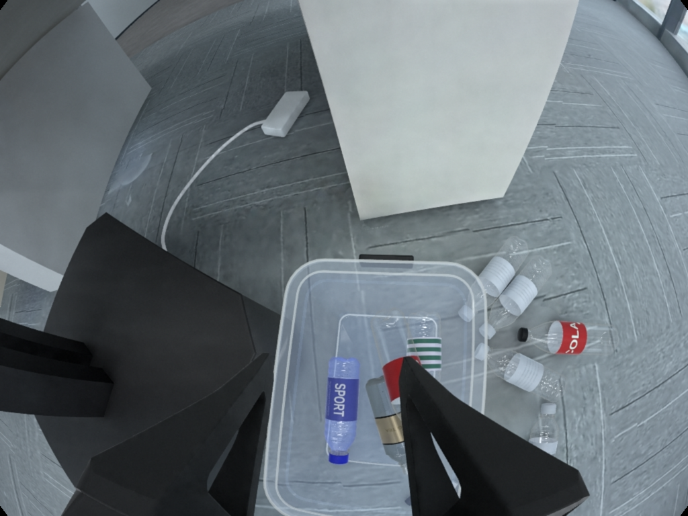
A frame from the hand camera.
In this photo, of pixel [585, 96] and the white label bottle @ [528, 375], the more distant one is pixel [585, 96].
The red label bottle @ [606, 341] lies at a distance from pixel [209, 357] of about 28 inches.
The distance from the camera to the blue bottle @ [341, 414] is 18 inches.
